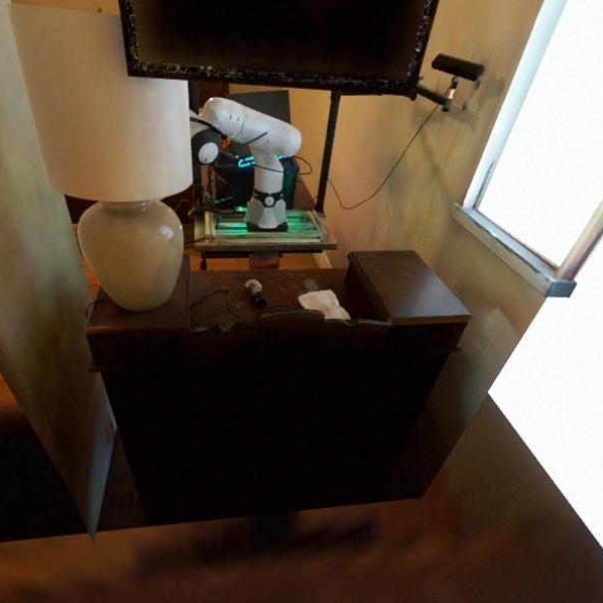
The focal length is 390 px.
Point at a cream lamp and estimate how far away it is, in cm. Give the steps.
Pixel: (144, 144)
Edge pixels: (89, 12), (157, 307)
Size in pixels = √((157 − 89)² + (307 − 12)²) = 303 px
True size ≈ 55.6 cm
Depth = focal length × true size / size in pixels = 390 × 55.6 / 303 = 71.6 cm
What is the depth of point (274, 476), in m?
1.47
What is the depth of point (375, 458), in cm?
148.7
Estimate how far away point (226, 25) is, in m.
0.57
